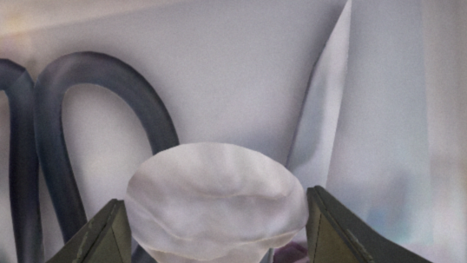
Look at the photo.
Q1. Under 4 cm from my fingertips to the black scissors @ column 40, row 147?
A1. nope

